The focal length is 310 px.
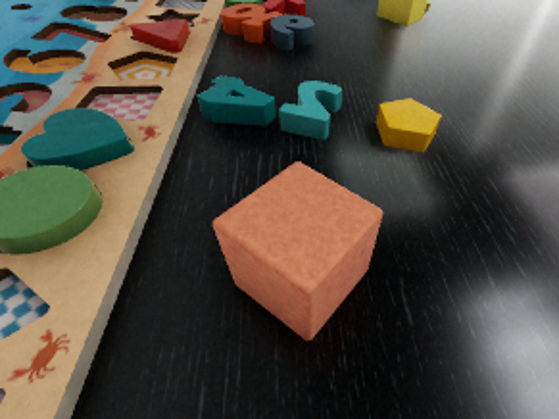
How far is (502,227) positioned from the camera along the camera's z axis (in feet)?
0.390

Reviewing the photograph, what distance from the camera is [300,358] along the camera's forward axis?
0.315 ft

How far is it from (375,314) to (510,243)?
0.232ft

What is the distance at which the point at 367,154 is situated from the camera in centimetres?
15.9

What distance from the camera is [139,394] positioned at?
9.7 centimetres

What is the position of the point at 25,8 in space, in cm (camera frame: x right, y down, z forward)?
(-16.3, -13.8, 27.9)

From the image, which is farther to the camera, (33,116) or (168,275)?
(33,116)

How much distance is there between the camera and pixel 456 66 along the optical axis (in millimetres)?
223

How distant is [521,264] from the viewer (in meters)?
0.106

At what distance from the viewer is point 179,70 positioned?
0.210 metres

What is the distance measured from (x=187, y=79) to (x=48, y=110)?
0.212ft

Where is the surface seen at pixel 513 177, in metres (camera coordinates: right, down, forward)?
(0.125, -0.017, 0.139)

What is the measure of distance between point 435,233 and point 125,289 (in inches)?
4.61

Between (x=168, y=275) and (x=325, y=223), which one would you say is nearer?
(x=325, y=223)

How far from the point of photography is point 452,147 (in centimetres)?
15.9

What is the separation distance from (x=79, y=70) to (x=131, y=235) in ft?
0.426

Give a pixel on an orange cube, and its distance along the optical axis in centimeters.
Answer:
(292, 268), 7.8 centimeters

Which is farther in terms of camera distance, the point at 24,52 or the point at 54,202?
the point at 24,52
